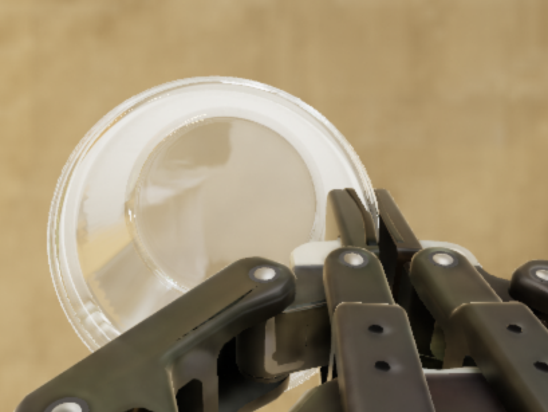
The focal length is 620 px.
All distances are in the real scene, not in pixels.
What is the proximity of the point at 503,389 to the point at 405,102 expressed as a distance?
14.1 cm

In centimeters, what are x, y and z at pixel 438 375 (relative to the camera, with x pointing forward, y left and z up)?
(9.9, -2.6, -2.7)

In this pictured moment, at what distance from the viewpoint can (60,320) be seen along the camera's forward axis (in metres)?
0.227

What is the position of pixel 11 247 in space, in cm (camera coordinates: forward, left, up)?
(22.2, 9.5, -1.5)

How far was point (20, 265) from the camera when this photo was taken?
0.732ft

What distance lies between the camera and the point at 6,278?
22.4cm

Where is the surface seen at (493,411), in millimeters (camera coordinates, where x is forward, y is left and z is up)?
(91, -32, -30)

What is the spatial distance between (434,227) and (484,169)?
26 mm

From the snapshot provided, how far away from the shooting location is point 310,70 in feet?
0.702

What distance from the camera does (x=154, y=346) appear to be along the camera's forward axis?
0.097 metres

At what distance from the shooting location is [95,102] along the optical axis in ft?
0.704

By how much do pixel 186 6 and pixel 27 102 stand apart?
65mm

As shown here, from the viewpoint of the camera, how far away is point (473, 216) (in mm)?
223

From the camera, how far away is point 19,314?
226mm

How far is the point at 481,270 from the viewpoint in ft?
0.442

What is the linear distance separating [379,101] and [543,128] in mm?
57

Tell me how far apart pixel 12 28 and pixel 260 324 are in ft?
0.497

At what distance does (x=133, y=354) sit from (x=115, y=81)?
0.139 m
